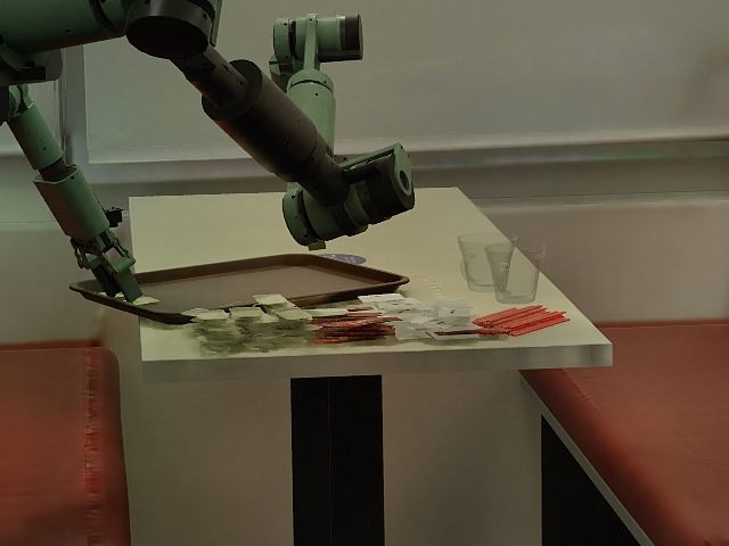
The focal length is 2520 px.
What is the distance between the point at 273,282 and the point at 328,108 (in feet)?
2.53

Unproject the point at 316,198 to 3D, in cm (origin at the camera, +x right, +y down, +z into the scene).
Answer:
(-5.3, -8.2, 276.9)

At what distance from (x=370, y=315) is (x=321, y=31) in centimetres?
46.1

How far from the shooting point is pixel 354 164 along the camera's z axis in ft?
9.28

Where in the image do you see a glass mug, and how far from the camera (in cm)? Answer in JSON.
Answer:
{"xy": [521, 276], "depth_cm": 347.4}

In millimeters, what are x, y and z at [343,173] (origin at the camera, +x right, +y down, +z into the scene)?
(-23, -109, 2761)

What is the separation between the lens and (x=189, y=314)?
3311 millimetres

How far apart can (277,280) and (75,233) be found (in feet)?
1.17

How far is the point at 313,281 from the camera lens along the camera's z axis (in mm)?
3668

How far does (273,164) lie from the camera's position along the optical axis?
2.67 m

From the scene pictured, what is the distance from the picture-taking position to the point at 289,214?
280.2 centimetres

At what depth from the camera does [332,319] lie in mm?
3327

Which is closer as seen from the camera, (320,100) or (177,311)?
(320,100)

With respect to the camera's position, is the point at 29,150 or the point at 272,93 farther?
the point at 29,150

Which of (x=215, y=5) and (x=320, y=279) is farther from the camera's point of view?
(x=320, y=279)

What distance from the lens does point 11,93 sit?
3.34m

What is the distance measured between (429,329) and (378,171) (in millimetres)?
565

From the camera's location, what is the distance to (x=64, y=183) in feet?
11.15
